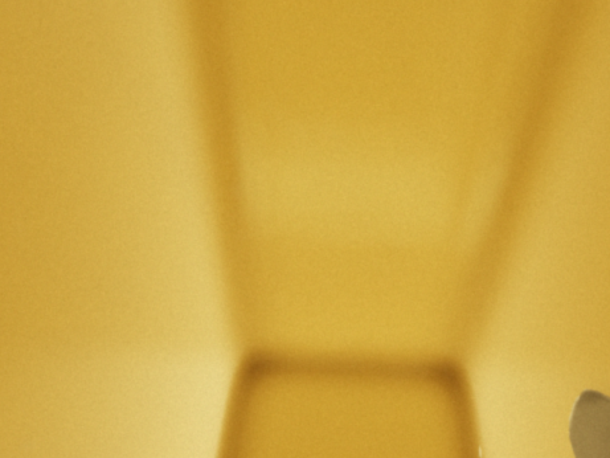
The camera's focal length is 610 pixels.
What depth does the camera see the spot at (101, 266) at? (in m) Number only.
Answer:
0.079
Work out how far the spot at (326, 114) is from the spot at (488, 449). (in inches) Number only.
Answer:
3.9
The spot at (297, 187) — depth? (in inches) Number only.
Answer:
5.7
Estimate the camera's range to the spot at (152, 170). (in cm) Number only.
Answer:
9.7
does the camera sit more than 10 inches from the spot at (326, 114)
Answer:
no
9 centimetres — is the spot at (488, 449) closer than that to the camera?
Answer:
no
